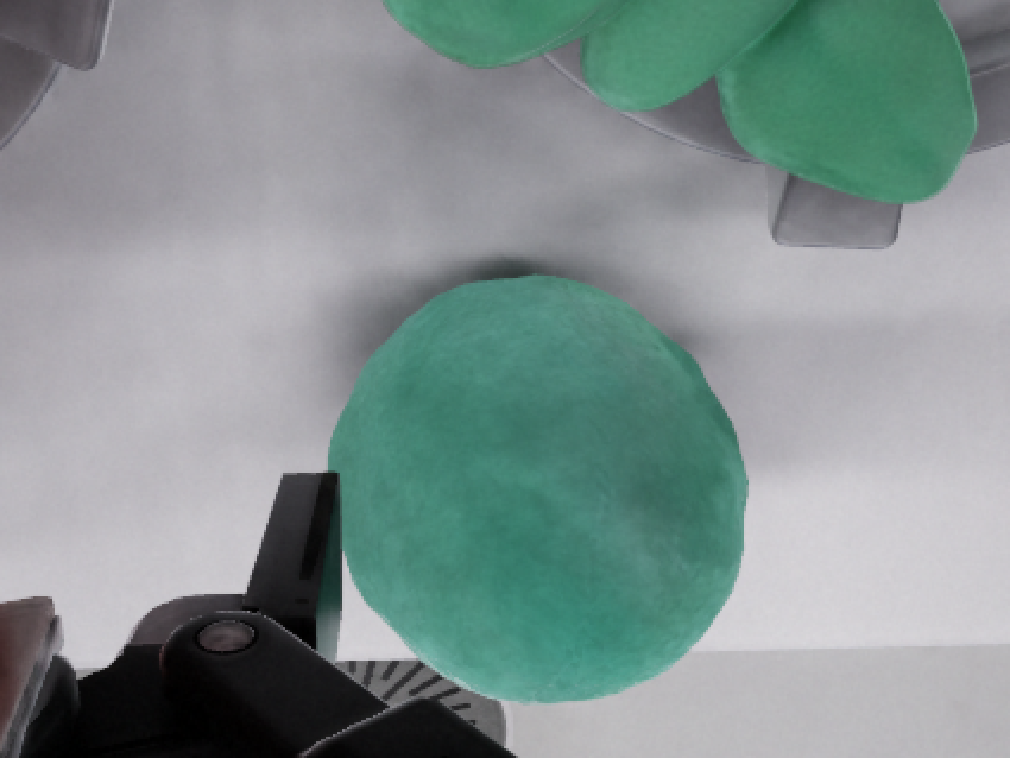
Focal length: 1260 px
**Question:** How wide does the green ball measure?
A: 36 millimeters
B: 20 millimeters
C: 64 millimeters
**Answer:** C: 64 millimeters

**Question:** Give me the range from the camera to the green ball.
A: 174 millimeters
B: 113 millimeters
C: 268 millimeters
**Answer:** A: 174 millimeters

